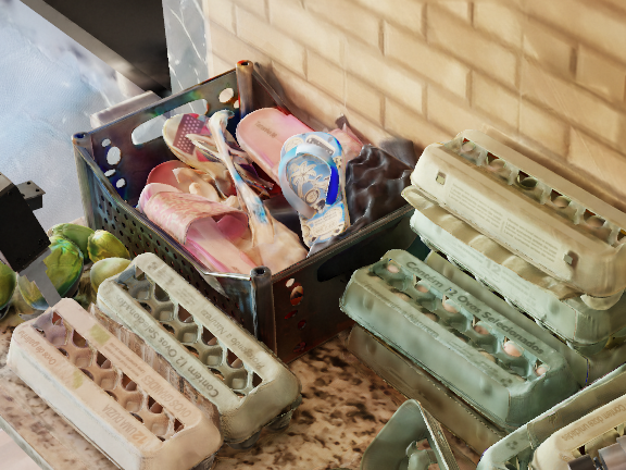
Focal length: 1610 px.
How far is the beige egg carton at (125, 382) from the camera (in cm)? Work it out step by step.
Real span: about 12.7 cm
Opposite edges: (80, 435), (154, 350)
Apparent span = sqrt((154 - 80)^2 + (435 - 350)^2) = 113 px
Depth = focal length * real span / apparent span = 1610 * 12.7 / 113 = 180.9 cm
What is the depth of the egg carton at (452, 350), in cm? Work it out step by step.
Real span: about 10.2 cm
Opposite edges: (434, 376), (486, 304)
Apparent span = sqrt((486 - 434)^2 + (376 - 304)^2) = 89 px
Depth = focal length * real span / apparent span = 1610 * 10.2 / 89 = 184.5 cm
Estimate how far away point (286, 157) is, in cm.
203.6
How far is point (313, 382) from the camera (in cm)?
190.2
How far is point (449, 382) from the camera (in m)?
1.755
